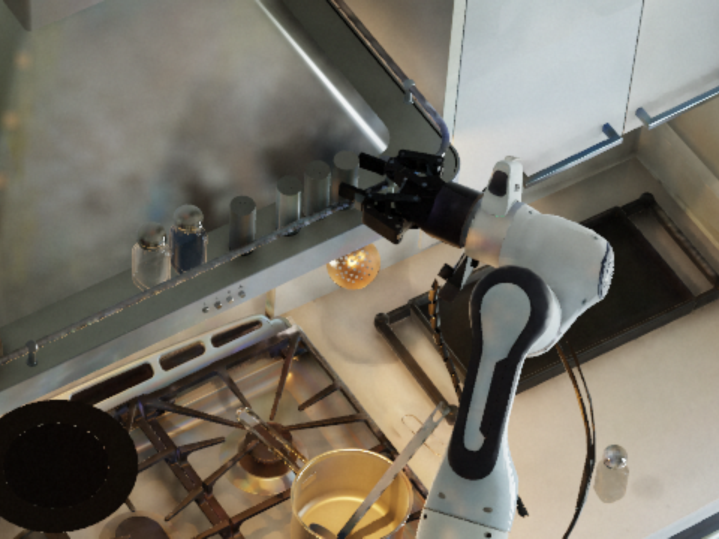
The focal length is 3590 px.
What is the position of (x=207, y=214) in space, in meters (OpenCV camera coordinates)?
(-0.191, -0.069, 4.499)

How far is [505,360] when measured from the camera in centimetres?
430.7

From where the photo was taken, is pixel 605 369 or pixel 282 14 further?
pixel 605 369

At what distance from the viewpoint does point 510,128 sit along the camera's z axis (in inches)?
191.57

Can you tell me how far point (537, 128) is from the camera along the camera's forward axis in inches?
193.11

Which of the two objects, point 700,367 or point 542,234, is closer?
point 542,234

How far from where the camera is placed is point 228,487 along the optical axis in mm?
5283

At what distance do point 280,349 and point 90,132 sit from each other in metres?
1.057

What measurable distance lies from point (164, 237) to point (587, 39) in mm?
754

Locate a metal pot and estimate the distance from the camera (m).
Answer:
(327, 484), 5.157 m

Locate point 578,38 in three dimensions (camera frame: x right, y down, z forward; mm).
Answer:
(294, -310, 4808)

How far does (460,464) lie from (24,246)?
0.595 m

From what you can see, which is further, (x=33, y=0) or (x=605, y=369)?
(x=605, y=369)

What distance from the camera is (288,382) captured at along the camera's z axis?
540.8 centimetres

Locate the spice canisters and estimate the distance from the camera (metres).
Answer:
(288, 186), 4.456 metres

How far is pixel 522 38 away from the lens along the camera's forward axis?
4.729 m

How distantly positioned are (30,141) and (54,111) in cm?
4.7

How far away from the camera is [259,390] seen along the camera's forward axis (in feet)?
17.703

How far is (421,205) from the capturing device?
445.1 centimetres
